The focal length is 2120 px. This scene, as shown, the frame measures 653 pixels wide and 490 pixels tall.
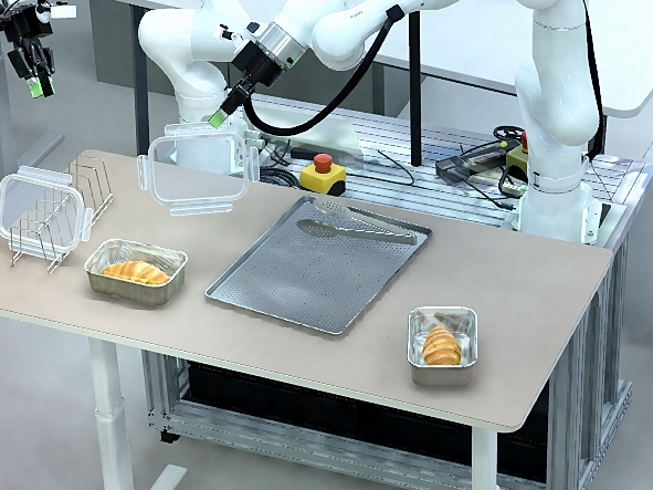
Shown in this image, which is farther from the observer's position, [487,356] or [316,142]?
[316,142]

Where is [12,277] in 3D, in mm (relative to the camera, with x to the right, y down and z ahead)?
(-630, 64, 4252)

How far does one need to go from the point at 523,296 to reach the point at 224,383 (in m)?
1.114

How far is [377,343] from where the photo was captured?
402.2cm

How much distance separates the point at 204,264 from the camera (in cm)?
426.4

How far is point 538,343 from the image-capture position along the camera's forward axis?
4004 mm

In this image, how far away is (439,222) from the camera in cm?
436.1

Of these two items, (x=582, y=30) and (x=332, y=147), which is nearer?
(x=582, y=30)

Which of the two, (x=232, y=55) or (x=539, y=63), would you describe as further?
(x=232, y=55)

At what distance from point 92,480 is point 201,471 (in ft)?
0.850

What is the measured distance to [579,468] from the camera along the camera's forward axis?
185.97 inches

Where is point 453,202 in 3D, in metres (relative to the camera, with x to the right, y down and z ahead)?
(0.281, -0.093, 4.682)

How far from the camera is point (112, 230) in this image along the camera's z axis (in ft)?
14.372

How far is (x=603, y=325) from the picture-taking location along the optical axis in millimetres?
4673

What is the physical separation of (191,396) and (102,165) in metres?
0.748

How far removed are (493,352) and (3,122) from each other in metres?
2.383

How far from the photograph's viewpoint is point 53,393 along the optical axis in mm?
5290
